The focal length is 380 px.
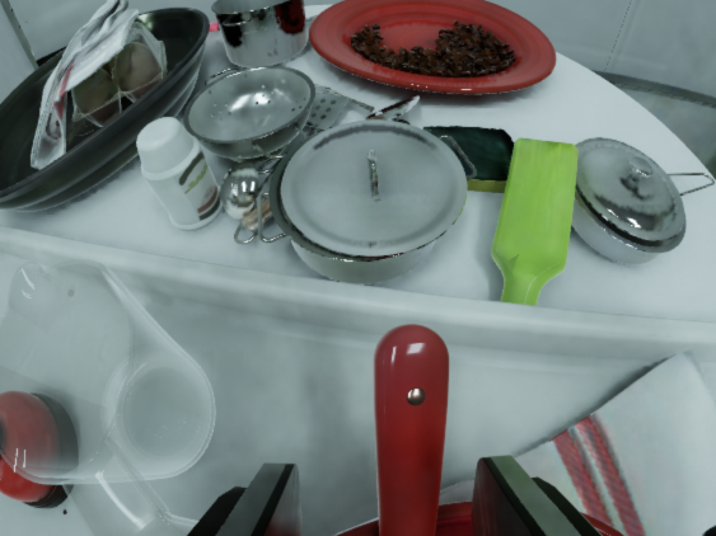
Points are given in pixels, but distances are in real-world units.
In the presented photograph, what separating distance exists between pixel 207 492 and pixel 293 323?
97mm

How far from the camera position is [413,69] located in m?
0.29

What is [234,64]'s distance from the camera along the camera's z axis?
1.138 ft

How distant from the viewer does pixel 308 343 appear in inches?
7.36

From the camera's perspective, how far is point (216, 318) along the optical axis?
7.70 inches

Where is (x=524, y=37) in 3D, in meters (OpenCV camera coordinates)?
(0.180, -0.252, 0.329)

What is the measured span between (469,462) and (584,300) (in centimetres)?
11.7

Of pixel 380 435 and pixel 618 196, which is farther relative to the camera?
pixel 618 196

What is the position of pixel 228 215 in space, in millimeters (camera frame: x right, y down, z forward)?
(-86, -35, 239)

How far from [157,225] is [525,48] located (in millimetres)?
379

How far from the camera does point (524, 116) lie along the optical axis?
0.28m

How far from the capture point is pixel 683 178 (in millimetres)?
244

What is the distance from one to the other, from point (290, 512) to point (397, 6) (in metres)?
0.49

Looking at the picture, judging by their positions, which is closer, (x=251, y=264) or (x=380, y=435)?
(x=380, y=435)

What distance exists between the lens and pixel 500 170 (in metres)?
0.23

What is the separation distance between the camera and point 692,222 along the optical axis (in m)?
0.22

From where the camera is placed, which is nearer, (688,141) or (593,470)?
(593,470)

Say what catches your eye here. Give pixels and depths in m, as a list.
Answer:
- round metal kitchenware (618,187): 0.195 m
- steel pot (402,263): 0.192 m
- steel bowl (235,142): 0.216 m
- red-handled utensil (401,513): 0.083 m
- clear cup (118,414): 0.087 m
